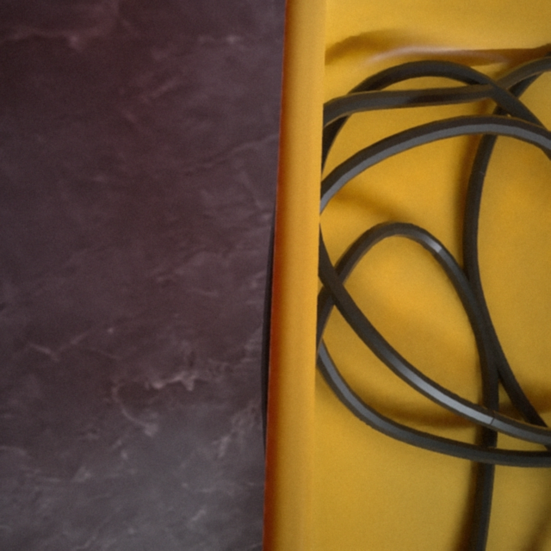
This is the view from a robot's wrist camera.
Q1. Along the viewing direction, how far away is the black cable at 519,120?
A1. 4.7 inches.

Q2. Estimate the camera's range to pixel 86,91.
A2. 11.6 inches.

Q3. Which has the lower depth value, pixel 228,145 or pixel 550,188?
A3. Pixel 550,188.

